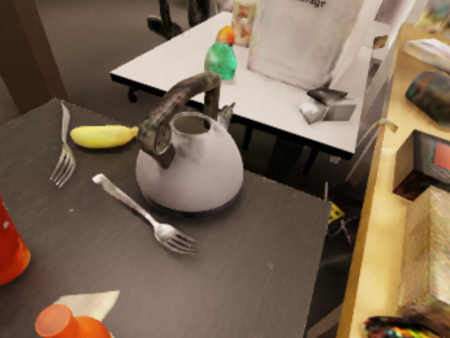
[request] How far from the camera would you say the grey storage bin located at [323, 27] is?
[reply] 654 millimeters.
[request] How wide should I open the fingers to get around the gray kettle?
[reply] 114 millimeters.
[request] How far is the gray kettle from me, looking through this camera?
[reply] 284 millimeters.
